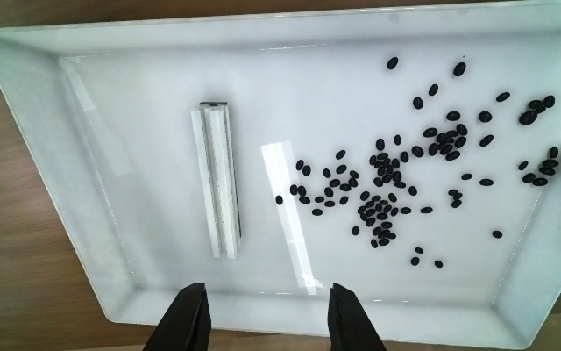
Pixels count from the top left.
Euclidean the silver aluminium profile bar near [215, 129]–the white tray near [279, 86] (centimetres) ... 5.3
the white tray near [279, 86] depth estimate (centimetres) ... 18.5
the silver aluminium profile bar near [215, 129] depth estimate (centimetres) ... 17.6
the surface at [232, 261] depth value (centimetres) ... 25.8
range to the surface at [19, 34] (centimetres) ... 15.9
